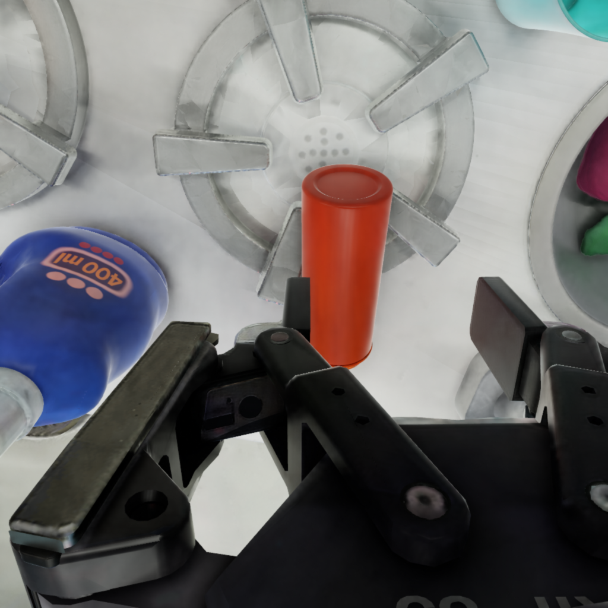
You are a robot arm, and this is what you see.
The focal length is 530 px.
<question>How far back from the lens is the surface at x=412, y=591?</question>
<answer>6.6 centimetres</answer>
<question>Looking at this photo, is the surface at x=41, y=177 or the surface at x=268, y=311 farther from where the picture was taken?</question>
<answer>the surface at x=268, y=311</answer>
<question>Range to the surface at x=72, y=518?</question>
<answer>6.9 centimetres</answer>
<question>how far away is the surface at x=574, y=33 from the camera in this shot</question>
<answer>17.0 centimetres</answer>
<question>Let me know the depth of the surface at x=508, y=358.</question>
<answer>14.1 centimetres</answer>
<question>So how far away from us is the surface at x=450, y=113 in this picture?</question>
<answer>22.3 centimetres</answer>
